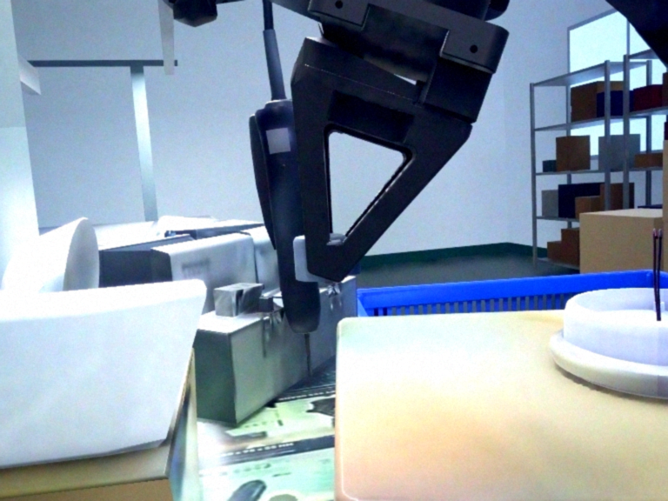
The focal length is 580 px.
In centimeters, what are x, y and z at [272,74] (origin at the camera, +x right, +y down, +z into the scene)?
(-5.5, -15.8, 51.8)

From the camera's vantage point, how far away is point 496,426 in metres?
0.274

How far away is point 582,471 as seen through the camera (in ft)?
0.750

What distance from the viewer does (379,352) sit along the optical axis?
0.401m

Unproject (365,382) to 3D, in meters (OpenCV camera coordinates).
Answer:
(0.019, 0.079, 0.344)

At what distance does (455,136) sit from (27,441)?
218 millimetres

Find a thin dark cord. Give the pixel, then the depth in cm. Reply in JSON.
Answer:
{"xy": [656, 283], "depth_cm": 32.4}

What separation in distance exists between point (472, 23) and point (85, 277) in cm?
30.9

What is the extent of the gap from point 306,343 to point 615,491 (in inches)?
14.08

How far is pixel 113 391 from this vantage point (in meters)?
0.252

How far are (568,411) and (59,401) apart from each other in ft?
0.778

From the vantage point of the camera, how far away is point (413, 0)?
18.2cm

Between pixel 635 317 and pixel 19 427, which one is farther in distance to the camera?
pixel 635 317

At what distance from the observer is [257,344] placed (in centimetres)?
51.1

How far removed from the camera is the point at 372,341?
1.410 ft

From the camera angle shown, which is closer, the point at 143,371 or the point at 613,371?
the point at 143,371

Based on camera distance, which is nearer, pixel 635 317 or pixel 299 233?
pixel 635 317

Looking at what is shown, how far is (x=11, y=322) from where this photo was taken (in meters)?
0.242
